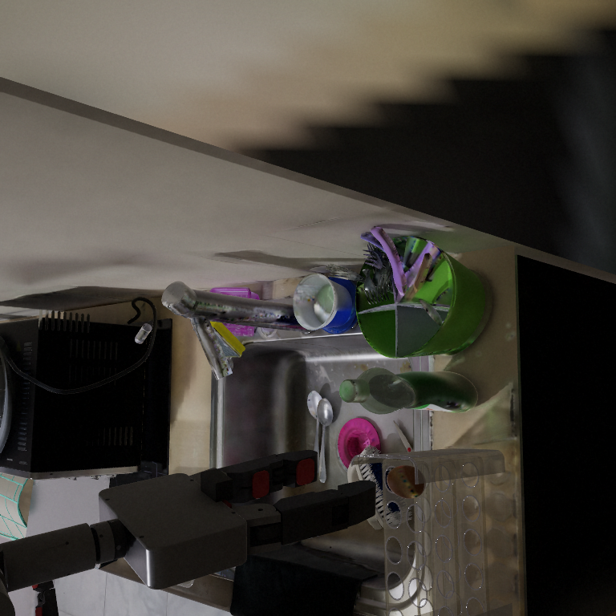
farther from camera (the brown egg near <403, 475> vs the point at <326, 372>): point at <326, 372>
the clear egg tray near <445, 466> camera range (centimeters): 96
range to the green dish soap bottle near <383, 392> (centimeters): 97
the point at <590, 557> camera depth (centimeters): 122
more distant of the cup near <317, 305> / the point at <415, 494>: cup near <317, 305>
